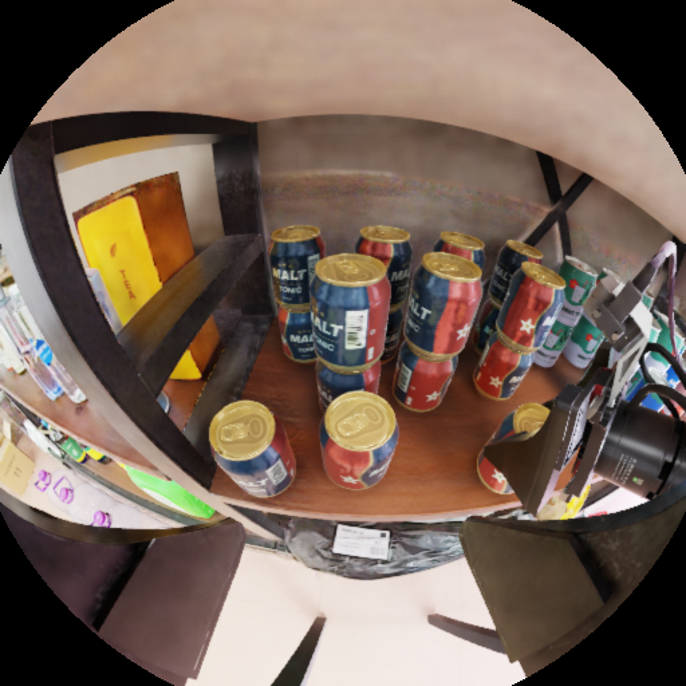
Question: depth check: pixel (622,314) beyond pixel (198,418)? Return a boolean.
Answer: false

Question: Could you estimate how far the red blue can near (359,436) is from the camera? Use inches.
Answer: roughly 7.3 inches

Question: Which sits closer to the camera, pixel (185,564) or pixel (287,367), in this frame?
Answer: pixel (185,564)

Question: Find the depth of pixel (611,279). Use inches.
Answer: roughly 4.2 inches

